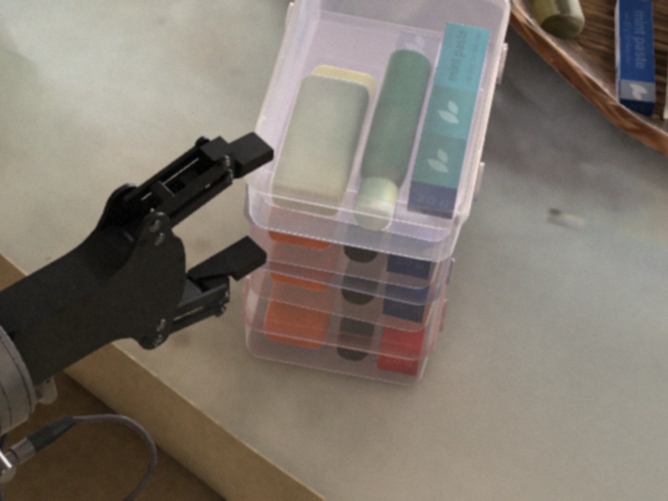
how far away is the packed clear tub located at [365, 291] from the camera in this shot roughly 107.1 centimeters
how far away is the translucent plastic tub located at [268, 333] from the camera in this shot roughly 110.2 centimeters
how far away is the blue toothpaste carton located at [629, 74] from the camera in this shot roughly 125.1 centimeters
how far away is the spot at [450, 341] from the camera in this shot roughly 114.8 centimeters
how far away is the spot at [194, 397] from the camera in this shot roughly 110.9 centimeters
